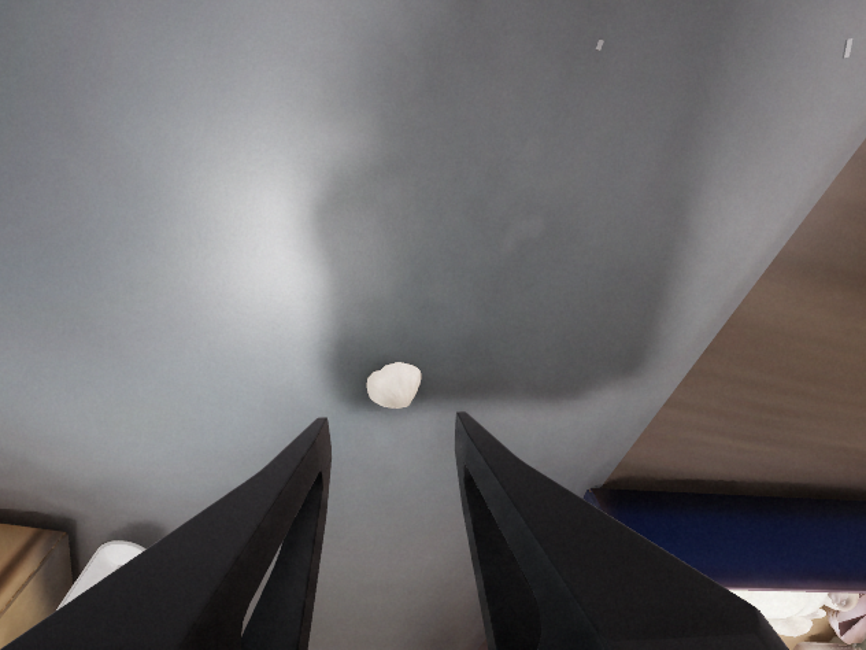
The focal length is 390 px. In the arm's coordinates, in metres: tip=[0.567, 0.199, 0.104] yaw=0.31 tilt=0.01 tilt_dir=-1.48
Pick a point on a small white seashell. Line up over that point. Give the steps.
Small white seashell: at (406, 380)
Spot straight below the gripper: (392, 393)
Gap right in the image ≈ 0.004 m
Gap up in the image ≈ 0.004 m
Image right, in the arm's axes = (cos(yaw), sin(yaw)) = (cos(0.31), sin(0.31)) = (0.952, 0.305)
Image up, in the arm's axes = (-sin(yaw), cos(yaw)) = (-0.305, 0.952)
Move = gap right × image right + gap up × image up = 0.004 × (0.952, 0.305) + 0.004 × (-0.305, 0.952) = (0.003, 0.005) m
Target = tip + move = (0.567, 0.199) + (0.003, 0.005) = (0.570, 0.204) m
Length of the move = √(0.003² + 0.005²) = 0.006 m
Lined up already (within 0.02 m)? 0.006 < 0.02, so yes
